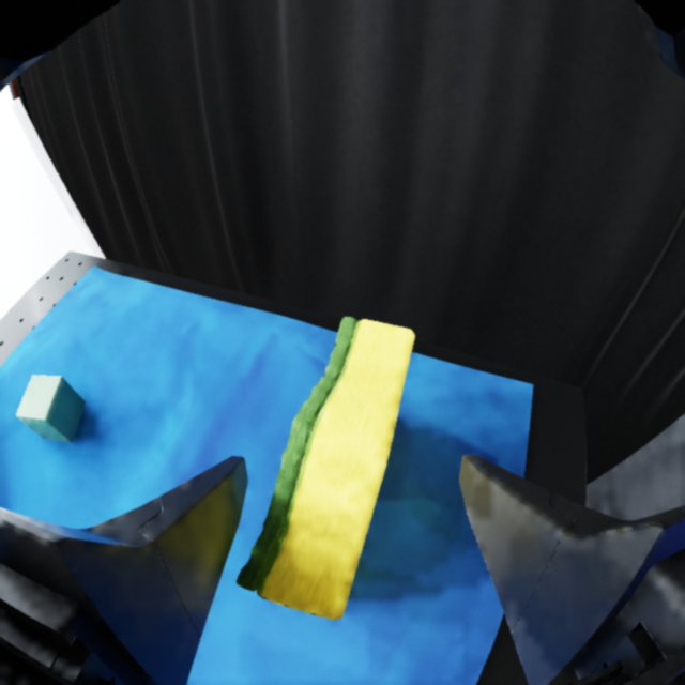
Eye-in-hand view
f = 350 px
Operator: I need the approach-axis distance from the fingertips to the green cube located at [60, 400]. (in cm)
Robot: 5.2 cm
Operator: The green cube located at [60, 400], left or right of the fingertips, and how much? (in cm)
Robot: 16.7 cm to the left
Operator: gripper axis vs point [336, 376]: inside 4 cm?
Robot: yes
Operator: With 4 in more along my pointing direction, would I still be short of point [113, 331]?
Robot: yes
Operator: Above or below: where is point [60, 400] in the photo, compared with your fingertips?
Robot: above
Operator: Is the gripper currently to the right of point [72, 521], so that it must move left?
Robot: yes
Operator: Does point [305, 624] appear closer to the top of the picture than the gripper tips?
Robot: no
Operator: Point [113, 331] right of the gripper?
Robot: no
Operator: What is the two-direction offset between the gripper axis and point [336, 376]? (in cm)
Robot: 0.6 cm to the left, 2.3 cm up
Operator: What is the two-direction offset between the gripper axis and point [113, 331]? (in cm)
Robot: 17.3 cm to the left, 2.2 cm up
